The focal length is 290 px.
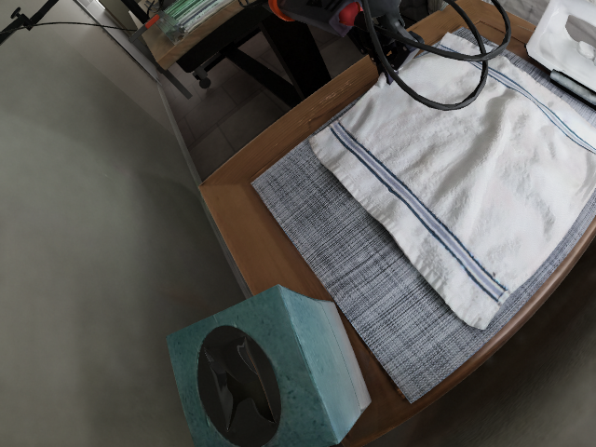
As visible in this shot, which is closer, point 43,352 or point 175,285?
point 43,352

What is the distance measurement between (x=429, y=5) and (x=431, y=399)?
99.5 centimetres

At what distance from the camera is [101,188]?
59.3 centimetres

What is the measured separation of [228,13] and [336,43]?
1.091 metres

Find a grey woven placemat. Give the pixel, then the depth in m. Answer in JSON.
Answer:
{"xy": [342, 224], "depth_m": 0.327}

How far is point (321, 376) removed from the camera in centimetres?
16.8

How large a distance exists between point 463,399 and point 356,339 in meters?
0.273

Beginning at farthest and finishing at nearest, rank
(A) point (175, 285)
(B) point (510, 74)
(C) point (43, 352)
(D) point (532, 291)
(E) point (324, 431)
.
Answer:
(A) point (175, 285) > (B) point (510, 74) > (C) point (43, 352) > (D) point (532, 291) > (E) point (324, 431)

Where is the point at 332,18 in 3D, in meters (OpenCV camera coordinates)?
(0.027, -0.157, 0.187)

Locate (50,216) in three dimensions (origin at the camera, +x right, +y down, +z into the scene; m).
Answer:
(-0.434, -0.012, 0.390)

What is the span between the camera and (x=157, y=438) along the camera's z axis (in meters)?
0.305

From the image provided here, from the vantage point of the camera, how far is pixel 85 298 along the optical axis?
1.212 ft

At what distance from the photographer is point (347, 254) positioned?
312mm

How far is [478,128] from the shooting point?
11.65 inches

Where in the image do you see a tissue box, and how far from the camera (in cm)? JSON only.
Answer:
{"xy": [291, 373], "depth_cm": 16.3}

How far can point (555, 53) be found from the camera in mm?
238

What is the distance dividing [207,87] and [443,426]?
194.1cm

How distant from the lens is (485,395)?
303 mm

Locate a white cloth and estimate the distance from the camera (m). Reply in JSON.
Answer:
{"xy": [472, 222], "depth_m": 0.262}

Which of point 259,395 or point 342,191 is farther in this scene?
point 342,191
